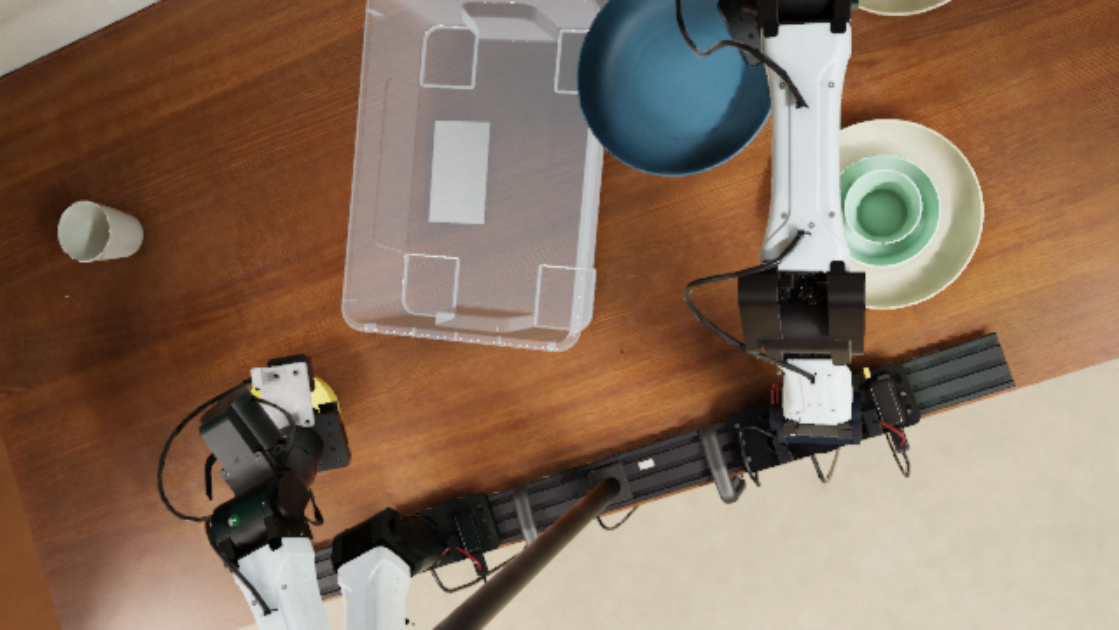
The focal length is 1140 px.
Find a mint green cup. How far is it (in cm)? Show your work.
Position in the image: (889, 203)
Opposite edges: (844, 206), (921, 206)
Span in pixels = 921 - 844 = 77 px
Actual span ≈ 7.7 cm
Distance = focal length × actual span / span in pixels = 1140 × 7.7 / 77 = 114.0 cm
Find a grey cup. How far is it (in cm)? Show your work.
Position in the image: (79, 228)
Opposite edges: (58, 231), (142, 231)
Span in pixels = 142 - 58 = 84 px
Actual span ≈ 10.1 cm
Distance = focal length × actual span / span in pixels = 1140 × 10.1 / 84 = 137.1 cm
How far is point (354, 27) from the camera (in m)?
1.417
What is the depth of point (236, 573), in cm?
103.8
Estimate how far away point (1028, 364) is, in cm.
122.0
